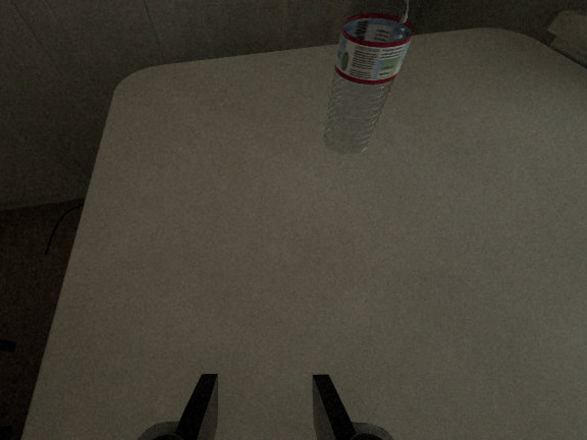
Is the water bottle @ (383,37) less than 0.14 m away from where the picture was taken? Return a boolean. Answer: false
Is the surface at (341,282) less than 0.6 m away from where the picture was taken? Return a boolean. Answer: true
Is the surface at (116,391) less than 0.5 m away from where the picture was taken? Return a boolean. Answer: true
Is the surface at (180,140) less than 0.1 m away from where the picture was taken? Return a boolean. Answer: false
Is the surface at (468,227) less than 0.5 m away from where the picture was taken? Return a boolean. Answer: true
Is the surface at (4,313) less than 0.4 m away from where the picture was taken? Return a boolean. Answer: false
Along the viewing direction, how far away is the surface at (584,309)? Answer: Looks like 0.262 m.
Range to the surface at (12,275)? Answer: The depth is 0.929 m.
